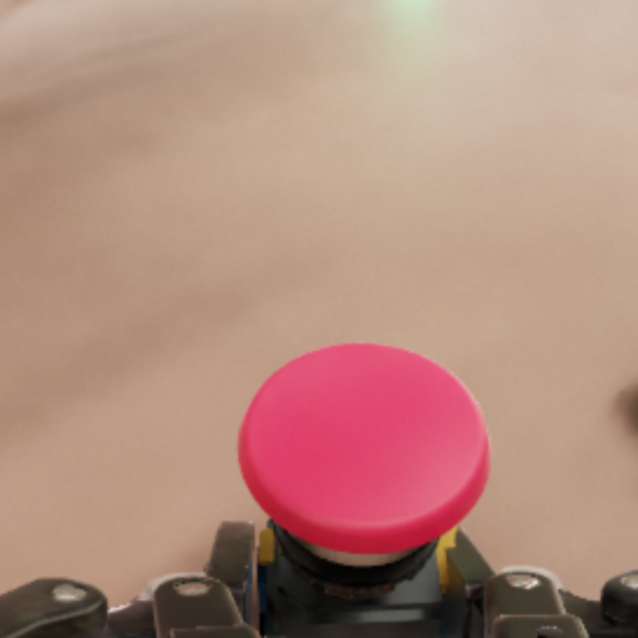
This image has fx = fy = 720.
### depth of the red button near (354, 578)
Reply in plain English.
About 11.0 cm from the camera.

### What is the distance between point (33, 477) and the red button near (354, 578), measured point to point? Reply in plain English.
Straight line: 11.5 cm.

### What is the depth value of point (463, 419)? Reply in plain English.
The camera is 10.7 cm from point (463, 419).

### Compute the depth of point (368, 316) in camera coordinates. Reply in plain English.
Maybe 24.1 cm.

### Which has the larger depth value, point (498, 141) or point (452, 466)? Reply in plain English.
Point (498, 141) is deeper.

